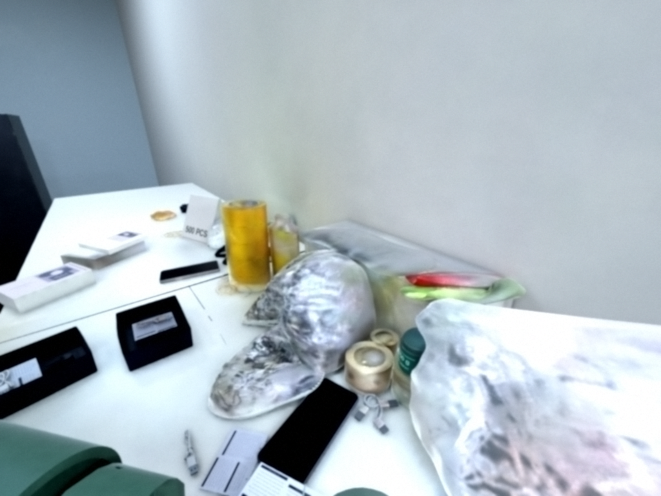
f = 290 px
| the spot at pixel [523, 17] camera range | 44 centimeters. |
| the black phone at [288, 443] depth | 42 centimeters. |
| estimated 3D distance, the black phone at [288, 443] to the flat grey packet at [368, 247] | 41 centimeters. |
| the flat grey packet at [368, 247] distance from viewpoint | 68 centimeters. |
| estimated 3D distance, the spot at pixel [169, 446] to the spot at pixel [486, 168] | 69 centimeters. |
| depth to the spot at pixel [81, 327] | 69 centimeters. |
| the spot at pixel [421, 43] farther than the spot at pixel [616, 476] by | 32 centimeters. |
